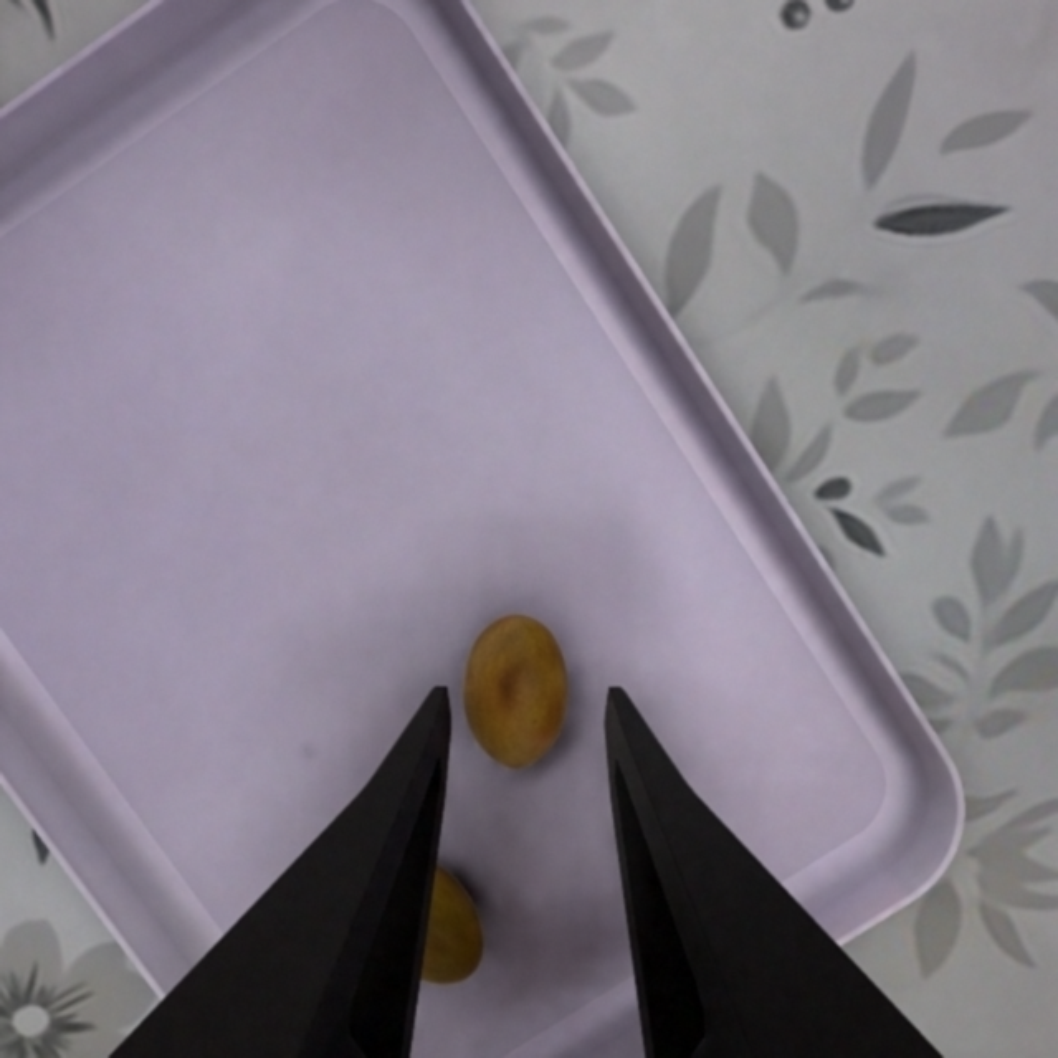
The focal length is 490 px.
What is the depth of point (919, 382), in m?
0.14
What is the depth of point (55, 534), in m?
0.14
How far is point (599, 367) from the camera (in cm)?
13.8
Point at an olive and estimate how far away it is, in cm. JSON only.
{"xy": [501, 690], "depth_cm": 11.7}
